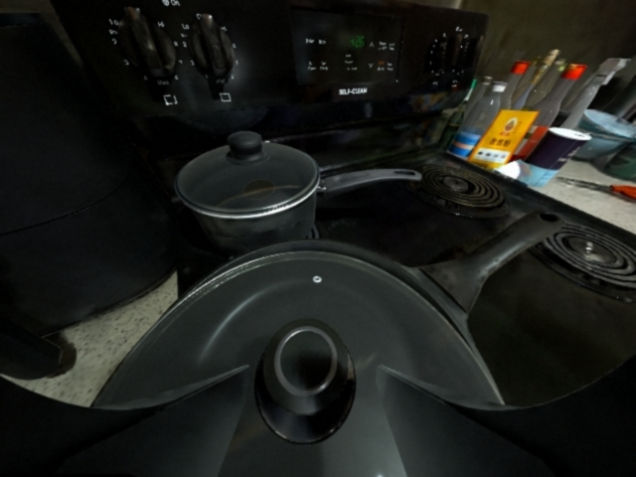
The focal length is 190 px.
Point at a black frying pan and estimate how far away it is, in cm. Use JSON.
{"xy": [450, 280], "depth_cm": 19.3}
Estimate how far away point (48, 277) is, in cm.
21.0
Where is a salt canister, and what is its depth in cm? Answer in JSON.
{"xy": [549, 160], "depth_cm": 53.2}
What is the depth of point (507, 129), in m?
0.53
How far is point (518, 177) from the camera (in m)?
0.49
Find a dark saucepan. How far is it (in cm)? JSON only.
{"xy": [240, 228], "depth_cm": 22.8}
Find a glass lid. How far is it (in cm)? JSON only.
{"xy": [261, 169], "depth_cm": 24.0}
